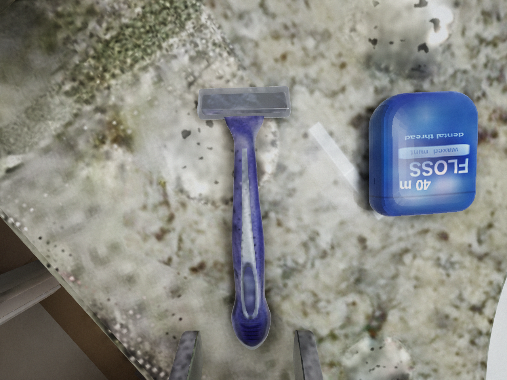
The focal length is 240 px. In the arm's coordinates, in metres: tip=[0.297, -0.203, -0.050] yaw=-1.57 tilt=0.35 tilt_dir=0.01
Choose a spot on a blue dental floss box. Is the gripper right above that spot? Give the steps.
Blue dental floss box: at (429, 136)
Going straight down, the gripper lands at: (248, 325)
Offset right in the image: about 0.074 m
Offset up in the image: about 0.086 m
Image right, in the arm's axes = (cos(yaw), sin(yaw)) = (cos(-1.57), sin(-1.57)) = (0.001, -1.000)
Image up, in the arm's axes = (-sin(yaw), cos(yaw)) = (1.000, 0.001)
Move = offset right * image right + offset up * image up = 0.074 * (0.001, -1.000) + 0.086 * (1.000, 0.001) = (0.086, -0.074) m
New position = tip + move = (0.297, -0.203) + (0.086, -0.074) = (0.383, -0.277) m
Length of the move = sqrt(0.086^2 + (-0.074)^2) = 0.113 m
Lined up (within 0.02 m)? 0.113 >= 0.02, so no
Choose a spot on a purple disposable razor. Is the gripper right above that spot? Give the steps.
Purple disposable razor: at (246, 214)
Going straight down, the gripper lands at: (248, 325)
Offset right in the image: about -0.001 m
Offset up in the image: about 0.055 m
Image right, in the arm's axes = (cos(yaw), sin(yaw)) = (cos(-1.57), sin(-1.57)) = (0.001, -1.000)
Image up, in the arm's axes = (-sin(yaw), cos(yaw)) = (1.000, 0.001)
Move = offset right * image right + offset up * image up = -0.001 * (0.001, -1.000) + 0.055 * (1.000, 0.001) = (0.055, 0.001) m
New position = tip + move = (0.297, -0.203) + (0.055, 0.001) = (0.352, -0.202) m
Length of the move = sqrt(0.055^2 + 0.001^2) = 0.055 m
Lined up (within 0.02 m)? 0.055 >= 0.02, so no
